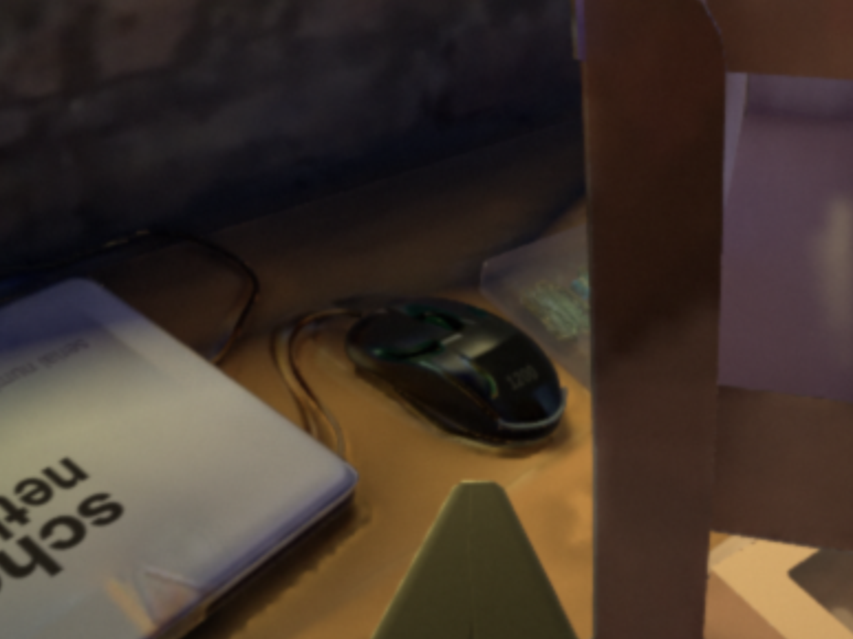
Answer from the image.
> width of the black computer mouse at pixel (x=492, y=358)?
6.8 centimeters
> Given the black computer mouse at pixel (x=492, y=358) and the beige window box at pixel (x=748, y=53), return the one closer to the camera.
the beige window box
> What's the physical length of the black computer mouse at pixel (x=492, y=358)?
11.8 centimeters
